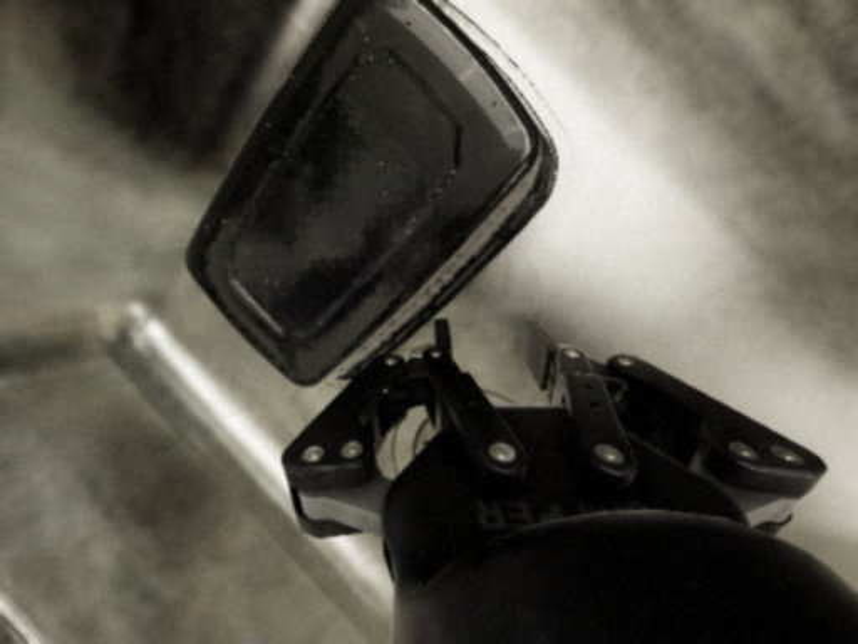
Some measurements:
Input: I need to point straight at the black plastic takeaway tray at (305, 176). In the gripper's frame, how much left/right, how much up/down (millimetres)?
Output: Left by 91 mm, up by 81 mm
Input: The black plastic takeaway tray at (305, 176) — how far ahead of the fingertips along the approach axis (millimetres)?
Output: 6 mm
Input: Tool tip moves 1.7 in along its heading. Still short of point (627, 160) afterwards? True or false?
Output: False
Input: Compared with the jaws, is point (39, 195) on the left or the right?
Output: Left
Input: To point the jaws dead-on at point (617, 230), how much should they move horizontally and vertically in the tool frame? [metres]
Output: Right by 0.070 m, up by 0.056 m
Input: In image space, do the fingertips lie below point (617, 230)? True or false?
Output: True
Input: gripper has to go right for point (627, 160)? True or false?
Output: True
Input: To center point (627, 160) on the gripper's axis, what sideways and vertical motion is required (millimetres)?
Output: Right by 70 mm, up by 89 mm
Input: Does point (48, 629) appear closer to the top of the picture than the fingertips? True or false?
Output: False
